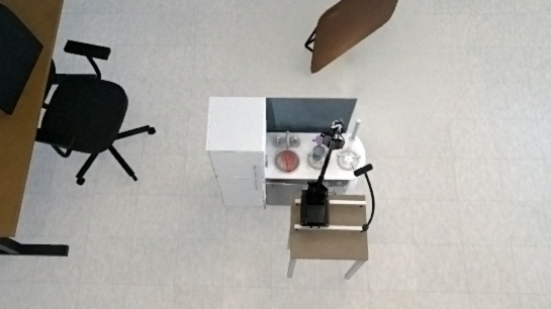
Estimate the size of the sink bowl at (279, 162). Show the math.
True span ≈ 15.6 cm
Opposite edges: (277, 151), (296, 170)
Span in the image = sqrt((296 - 277)^2 + (170 - 151)^2) = 27 px
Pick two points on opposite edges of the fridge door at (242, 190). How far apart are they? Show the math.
True span ≈ 25.8 cm
Opposite edges: (220, 190), (262, 190)
Span in the image = 262 - 220 = 42 px
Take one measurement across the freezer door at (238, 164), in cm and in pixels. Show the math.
True span ≈ 26.0 cm
Opposite edges: (212, 163), (261, 165)
Span in the image = sqrt((261 - 212)^2 + (165 - 163)^2) = 49 px
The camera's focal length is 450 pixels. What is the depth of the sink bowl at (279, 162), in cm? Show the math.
Distance from the camera = focal length * true span / span in the image = 450 * 15.6 / 27 = 260.0 cm
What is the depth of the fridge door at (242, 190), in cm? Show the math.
Distance from the camera = focal length * true span / span in the image = 450 * 25.8 / 42 = 276.4 cm
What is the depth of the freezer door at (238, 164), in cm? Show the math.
Distance from the camera = focal length * true span / span in the image = 450 * 26.0 / 49 = 238.8 cm
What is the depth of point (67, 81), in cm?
283.3
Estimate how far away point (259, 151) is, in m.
2.223
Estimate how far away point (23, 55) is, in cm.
248.2
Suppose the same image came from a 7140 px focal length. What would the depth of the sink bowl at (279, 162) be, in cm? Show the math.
Distance from the camera = focal length * true span / span in the image = 7140 * 15.6 / 27 = 4125.3 cm
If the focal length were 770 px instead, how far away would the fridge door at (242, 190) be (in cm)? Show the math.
Distance from the camera = focal length * true span / span in the image = 770 * 25.8 / 42 = 473.0 cm
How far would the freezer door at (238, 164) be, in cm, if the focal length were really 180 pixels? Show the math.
Distance from the camera = focal length * true span / span in the image = 180 * 26.0 / 49 = 95.5 cm
